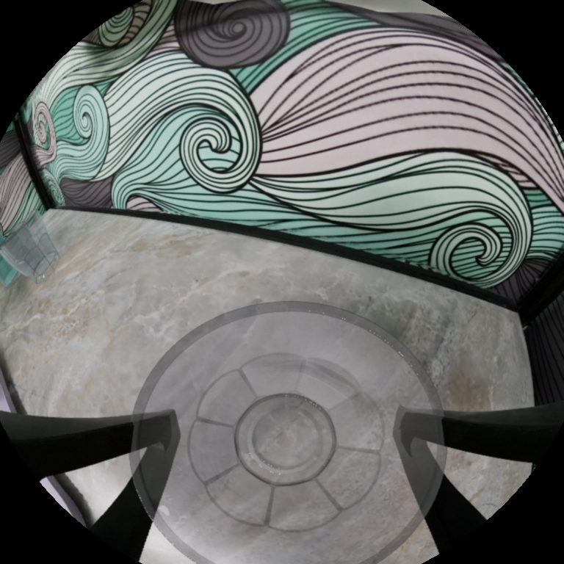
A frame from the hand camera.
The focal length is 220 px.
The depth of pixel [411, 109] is 11.9 centimetres.
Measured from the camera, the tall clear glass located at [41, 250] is 16.7 centimetres away.
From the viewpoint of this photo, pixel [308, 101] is 14.7 centimetres away.
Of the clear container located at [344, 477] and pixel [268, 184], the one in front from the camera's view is the clear container located at [344, 477].
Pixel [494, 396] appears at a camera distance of 10.3 centimetres.
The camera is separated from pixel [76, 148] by 23.9 centimetres.
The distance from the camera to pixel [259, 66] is 12.8 centimetres.
